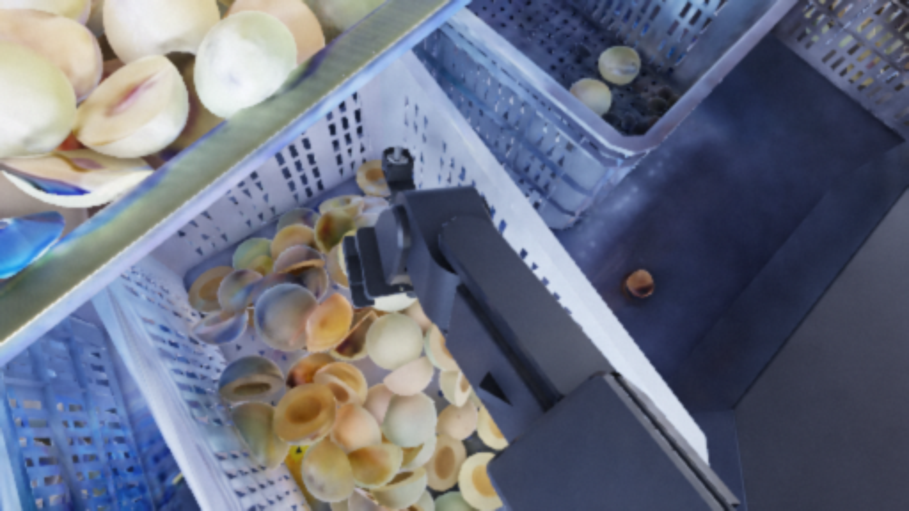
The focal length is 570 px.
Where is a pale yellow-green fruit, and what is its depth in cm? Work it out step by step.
Location: (622, 71)
Endpoints: (605, 50), (633, 78)
Span in the image = √((633 - 605)² + (78 - 50)²) = 40 px
Physical span ≈ 6.2 cm
Distance from the camera = focal length · physical span / span in the image = 570 · 6.2 / 40 = 88.3 cm
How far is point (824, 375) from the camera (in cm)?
52.7
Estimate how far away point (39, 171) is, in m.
0.294
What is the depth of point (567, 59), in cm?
89.3
